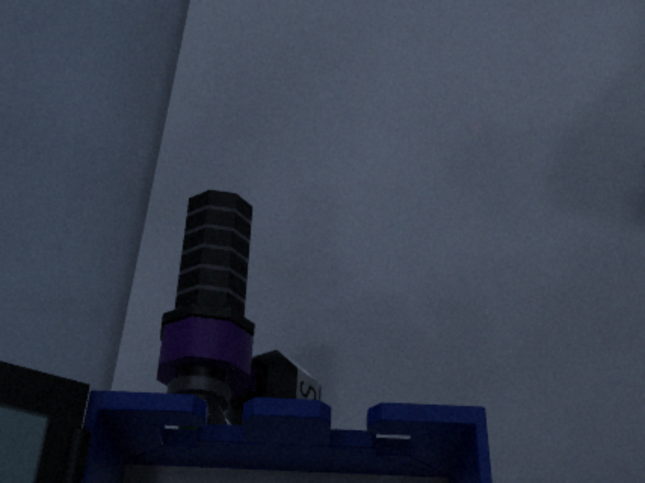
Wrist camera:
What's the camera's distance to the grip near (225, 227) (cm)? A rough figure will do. 28 centimeters or so.
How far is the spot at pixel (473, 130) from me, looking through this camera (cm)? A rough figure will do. Estimated at 44 centimeters.
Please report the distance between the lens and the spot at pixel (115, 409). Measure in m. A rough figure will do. Estimated at 0.20 meters.
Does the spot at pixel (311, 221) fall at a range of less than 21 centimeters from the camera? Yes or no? no
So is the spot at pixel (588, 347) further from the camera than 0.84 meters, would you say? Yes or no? no
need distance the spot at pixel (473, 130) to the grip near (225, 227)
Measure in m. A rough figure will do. Close to 0.21 meters.
